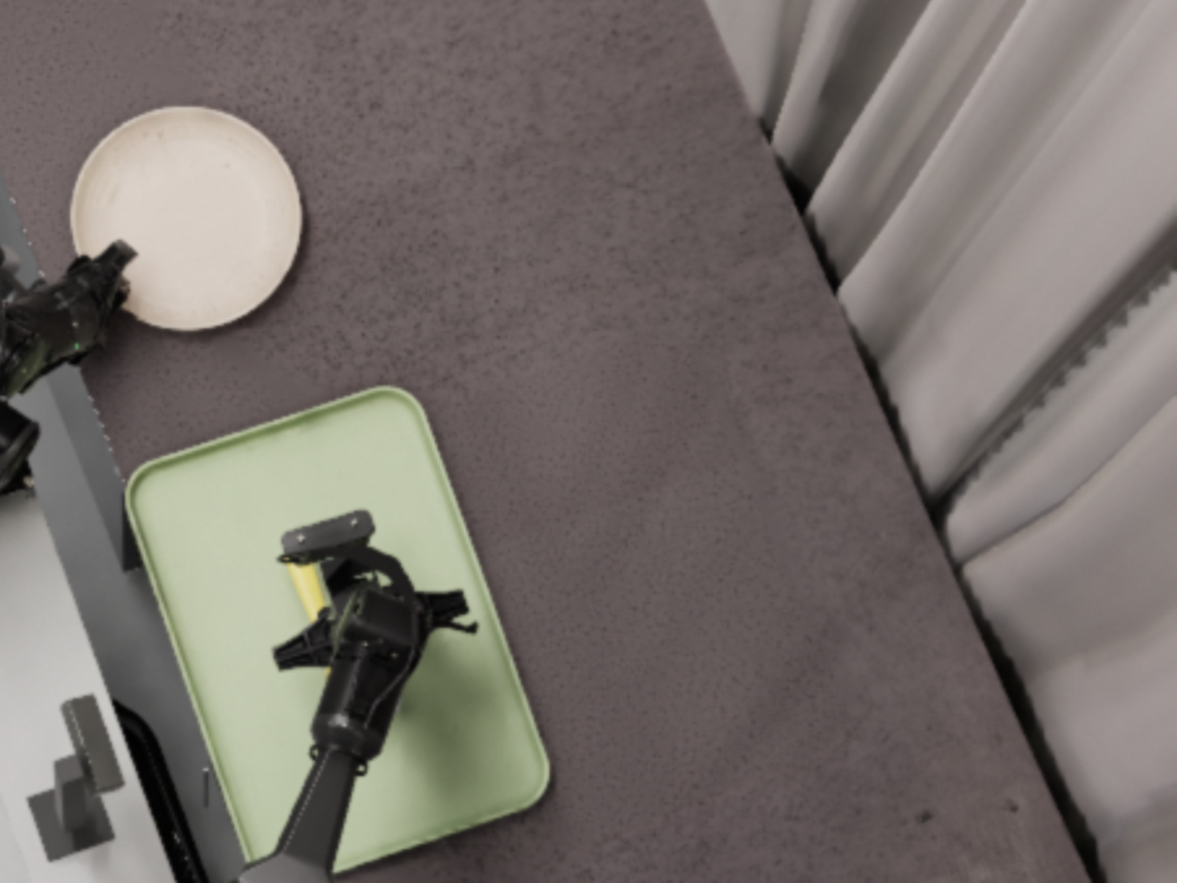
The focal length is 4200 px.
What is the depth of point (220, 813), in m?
4.257
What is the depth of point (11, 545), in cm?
361.7
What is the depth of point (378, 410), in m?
3.545
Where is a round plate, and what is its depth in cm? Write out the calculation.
Pixel: (186, 162)
Edges: (120, 126), (257, 306)
Size in the image = sqrt((257 - 120)^2 + (306 - 126)^2) = 226 px
True size ≈ 19.6 cm
Distance from the camera = focal length * true size / size in the image = 4200 * 19.6 / 226 = 364.2 cm
